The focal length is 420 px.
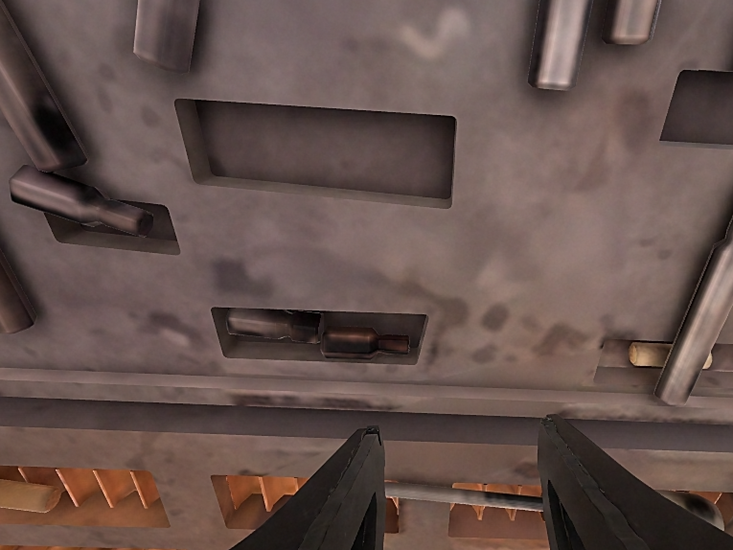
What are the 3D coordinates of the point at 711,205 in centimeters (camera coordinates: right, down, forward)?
(9.6, -1.9, 10.2)

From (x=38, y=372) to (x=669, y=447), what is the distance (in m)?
0.22

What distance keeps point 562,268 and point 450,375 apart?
0.171 feet

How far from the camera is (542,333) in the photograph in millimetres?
127

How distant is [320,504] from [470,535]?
5.03 inches

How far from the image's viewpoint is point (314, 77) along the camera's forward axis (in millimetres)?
109

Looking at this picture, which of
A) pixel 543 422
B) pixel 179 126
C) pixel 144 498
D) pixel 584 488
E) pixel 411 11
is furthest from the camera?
pixel 144 498

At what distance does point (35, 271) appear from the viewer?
0.15 m

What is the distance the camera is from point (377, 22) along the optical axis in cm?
10.2

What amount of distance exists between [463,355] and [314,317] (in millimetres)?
50

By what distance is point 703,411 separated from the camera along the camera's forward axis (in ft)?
0.40

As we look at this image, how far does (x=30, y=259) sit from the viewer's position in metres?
0.14

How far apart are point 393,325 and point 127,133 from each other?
0.09 m

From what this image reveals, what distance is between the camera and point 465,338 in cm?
13.3

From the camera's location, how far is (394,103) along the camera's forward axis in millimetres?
108

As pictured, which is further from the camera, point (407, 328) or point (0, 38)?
point (407, 328)

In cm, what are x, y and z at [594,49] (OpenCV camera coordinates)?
(5.4, -5.2, 9.4)

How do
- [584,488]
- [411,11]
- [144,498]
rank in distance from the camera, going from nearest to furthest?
[584,488] < [411,11] < [144,498]

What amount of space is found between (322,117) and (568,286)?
85 mm

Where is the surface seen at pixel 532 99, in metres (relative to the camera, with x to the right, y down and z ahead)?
(0.042, -0.042, 0.101)

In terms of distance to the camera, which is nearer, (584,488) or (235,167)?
(584,488)

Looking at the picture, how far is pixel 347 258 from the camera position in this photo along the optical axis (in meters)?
0.13

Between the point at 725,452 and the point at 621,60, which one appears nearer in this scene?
the point at 621,60
